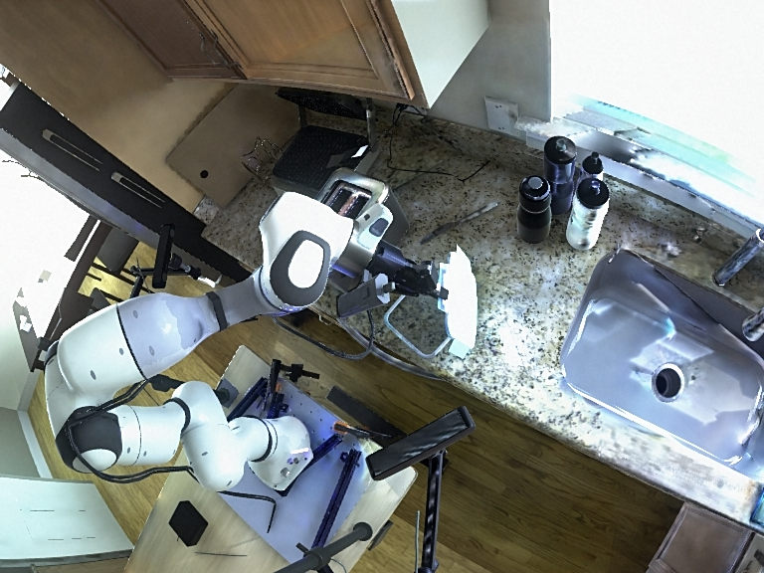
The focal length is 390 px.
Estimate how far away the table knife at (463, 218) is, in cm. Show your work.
True span ≈ 23.5 cm
Edges: (419, 241), (495, 202)
Apparent span = √((495 - 419)² + (241 - 202)²) = 85 px
Depth = focal length × true span / apparent span = 390 × 23.5 / 85 = 107.8 cm
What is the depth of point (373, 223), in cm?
59.6
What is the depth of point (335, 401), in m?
1.852
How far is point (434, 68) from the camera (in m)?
0.541
